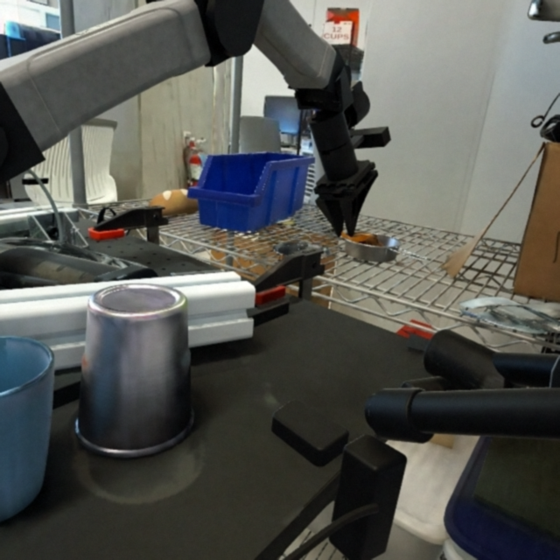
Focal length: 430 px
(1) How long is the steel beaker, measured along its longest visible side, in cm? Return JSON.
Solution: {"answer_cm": 8.5}
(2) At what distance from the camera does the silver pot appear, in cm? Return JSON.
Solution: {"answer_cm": 69.9}
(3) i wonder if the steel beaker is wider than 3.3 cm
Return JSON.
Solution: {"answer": true}
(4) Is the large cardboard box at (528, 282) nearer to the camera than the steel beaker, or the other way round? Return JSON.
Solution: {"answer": "steel beaker"}
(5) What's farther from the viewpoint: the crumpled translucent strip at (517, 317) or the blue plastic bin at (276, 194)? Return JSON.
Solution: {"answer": "blue plastic bin"}
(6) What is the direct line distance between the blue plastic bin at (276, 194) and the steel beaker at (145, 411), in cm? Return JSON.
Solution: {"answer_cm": 73.4}
